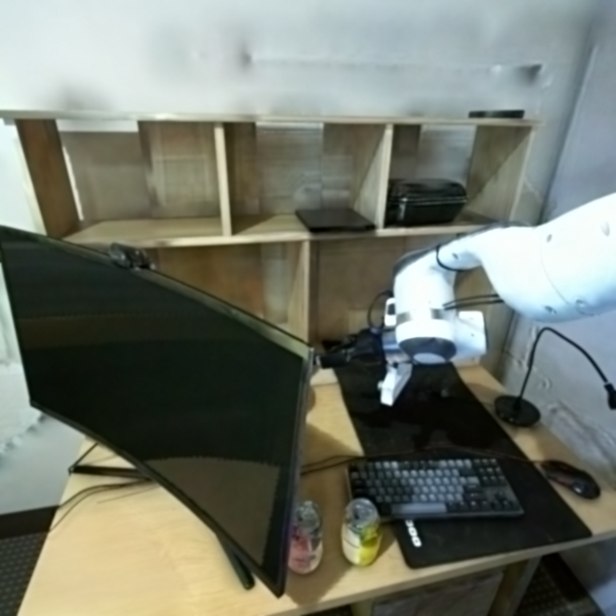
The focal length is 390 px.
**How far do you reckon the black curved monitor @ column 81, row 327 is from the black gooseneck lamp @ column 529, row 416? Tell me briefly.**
Roughly 112.8 centimetres in a straight line.

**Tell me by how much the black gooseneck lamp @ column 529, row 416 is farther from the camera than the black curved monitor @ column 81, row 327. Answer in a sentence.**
The black gooseneck lamp @ column 529, row 416 is farther by 34.9 centimetres.

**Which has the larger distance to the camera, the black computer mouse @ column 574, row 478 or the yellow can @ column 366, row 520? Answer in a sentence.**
The black computer mouse is the more distant one.

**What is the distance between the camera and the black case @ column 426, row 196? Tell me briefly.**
Close to 101.9 centimetres.

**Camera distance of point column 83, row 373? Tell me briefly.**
77.2 centimetres from the camera.

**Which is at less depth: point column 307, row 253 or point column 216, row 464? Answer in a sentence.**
That's point column 216, row 464.

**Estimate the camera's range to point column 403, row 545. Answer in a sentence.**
It's about 76.4 centimetres away.

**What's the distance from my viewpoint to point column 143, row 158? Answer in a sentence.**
The camera is 104.4 centimetres from point column 143, row 158.

